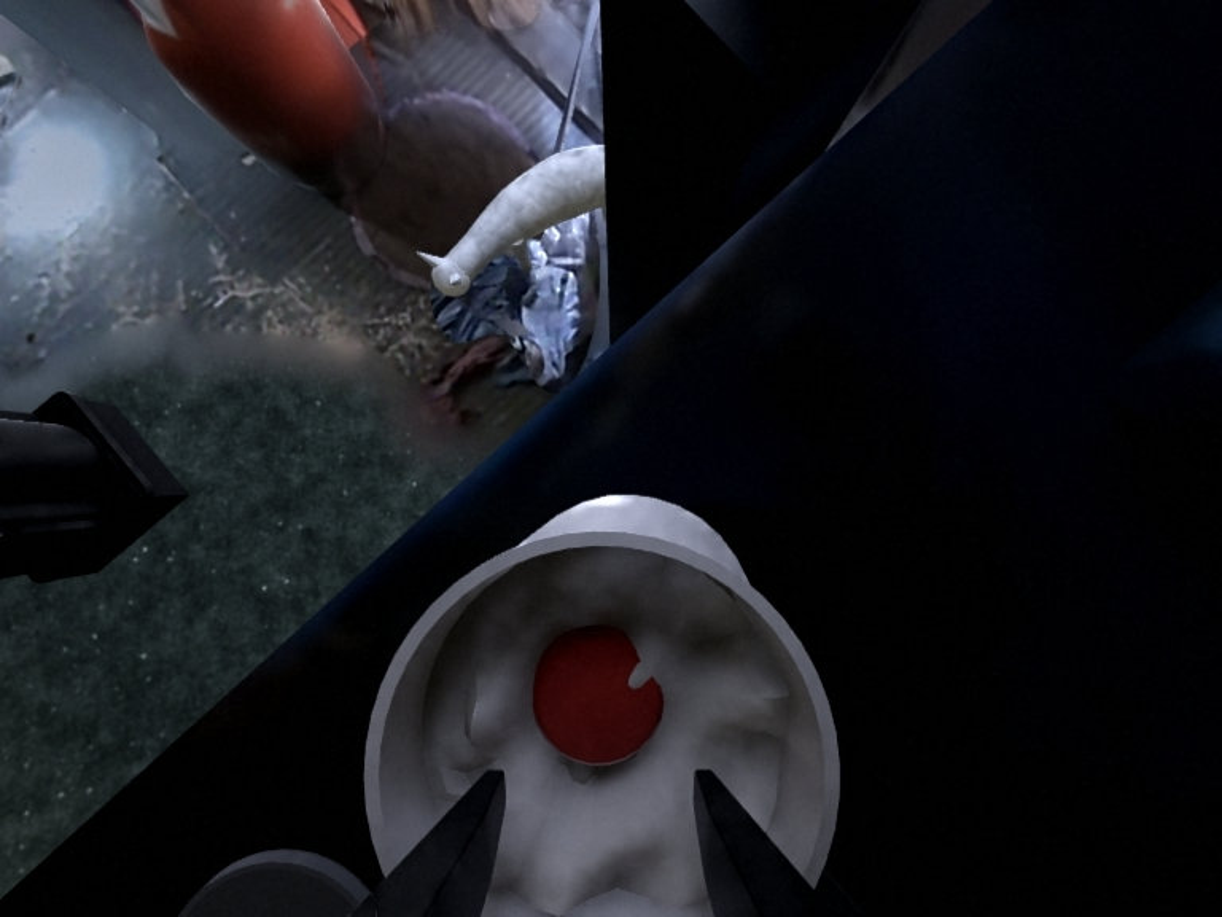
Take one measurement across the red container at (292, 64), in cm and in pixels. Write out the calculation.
Physical size ≈ 28.8 cm
Opposite edges: (207, 116), (340, 36)
Apparent size = √((340 − 207)² + (116 − 36)²) = 155 px
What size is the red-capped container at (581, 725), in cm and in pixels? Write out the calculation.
Physical size ≈ 3.9 cm
Opposite edges: (555, 639), (630, 755)
Apparent size = √((630 − 555)² + (755 − 639)²) = 138 px
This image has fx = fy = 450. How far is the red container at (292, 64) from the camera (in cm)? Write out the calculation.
Depth = focal length × physical size ÷ apparent size = 450 × 28.8 ÷ 155 = 83.6 cm
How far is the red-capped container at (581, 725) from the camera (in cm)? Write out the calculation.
Depth = focal length × physical size ÷ apparent size = 450 × 3.9 ÷ 138 = 12.7 cm
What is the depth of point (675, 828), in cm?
12.5
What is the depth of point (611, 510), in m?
0.12
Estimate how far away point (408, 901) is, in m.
0.07
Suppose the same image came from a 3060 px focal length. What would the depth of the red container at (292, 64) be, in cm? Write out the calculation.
Depth = focal length × physical size ÷ apparent size = 3060 × 28.8 ÷ 155 = 568.6 cm
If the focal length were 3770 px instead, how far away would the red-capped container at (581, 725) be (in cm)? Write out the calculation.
Depth = focal length × physical size ÷ apparent size = 3770 × 3.9 ÷ 138 = 106.5 cm
